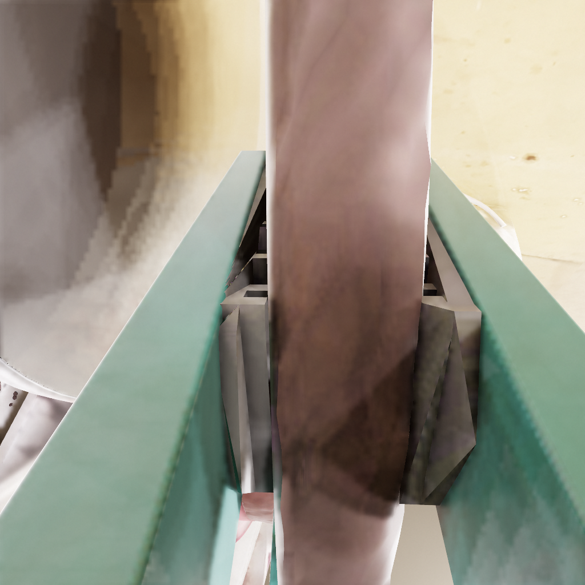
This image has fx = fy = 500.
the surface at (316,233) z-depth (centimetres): 3.9
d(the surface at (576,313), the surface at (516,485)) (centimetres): 128.8
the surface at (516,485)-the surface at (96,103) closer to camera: surface at (516,485)
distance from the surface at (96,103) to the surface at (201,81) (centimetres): 8.0
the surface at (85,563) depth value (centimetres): 2.2
